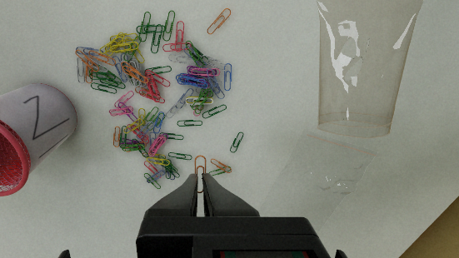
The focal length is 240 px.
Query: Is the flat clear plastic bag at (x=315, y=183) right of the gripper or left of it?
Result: right
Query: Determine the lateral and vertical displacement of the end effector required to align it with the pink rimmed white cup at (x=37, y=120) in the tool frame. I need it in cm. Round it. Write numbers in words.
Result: sixteen centimetres left; two centimetres up
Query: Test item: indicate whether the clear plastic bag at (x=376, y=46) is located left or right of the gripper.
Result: right
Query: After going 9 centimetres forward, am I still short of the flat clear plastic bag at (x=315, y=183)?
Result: yes
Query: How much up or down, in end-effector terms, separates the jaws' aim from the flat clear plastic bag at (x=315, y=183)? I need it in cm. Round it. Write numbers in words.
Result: eight centimetres down
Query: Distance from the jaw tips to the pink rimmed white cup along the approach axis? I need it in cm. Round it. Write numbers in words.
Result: eight centimetres
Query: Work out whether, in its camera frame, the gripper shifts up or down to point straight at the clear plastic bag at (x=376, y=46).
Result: up
